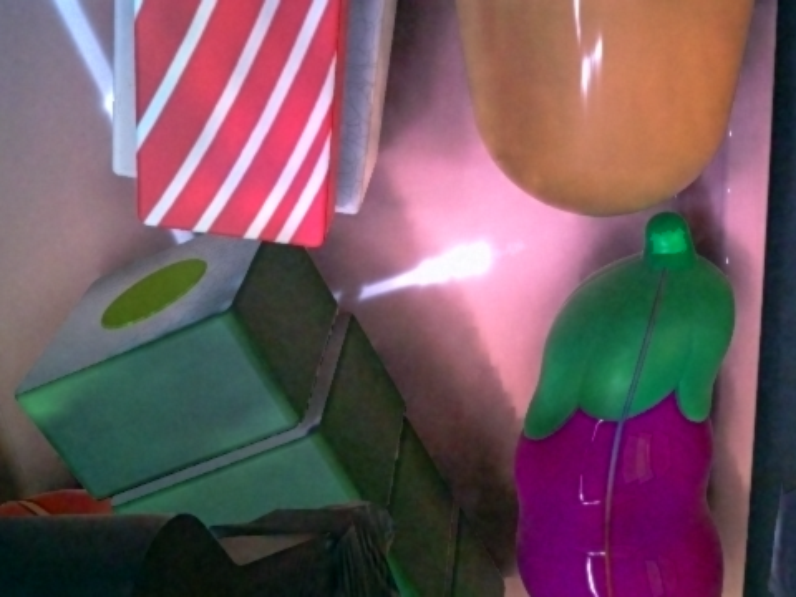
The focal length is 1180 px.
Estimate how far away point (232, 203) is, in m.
0.160
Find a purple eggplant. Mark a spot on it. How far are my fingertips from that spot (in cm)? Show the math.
Where the fingertips would meet: pixel (584, 535), depth ≈ 15.4 cm
Purple eggplant: pixel (601, 526), depth ≈ 18.8 cm
Forward = object depth − fingertip depth = 18.8 − 15.4 = 3.4 cm
Right of the fingertips ≈ 0.4 cm
Down from the fingertips ≈ 0.5 cm
Straight-line distance = √(forward² + right² + down²) = √(3.4² + 0.4² + 0.5²) = 3.5 cm
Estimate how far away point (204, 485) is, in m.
0.179
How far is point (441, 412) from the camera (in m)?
0.217
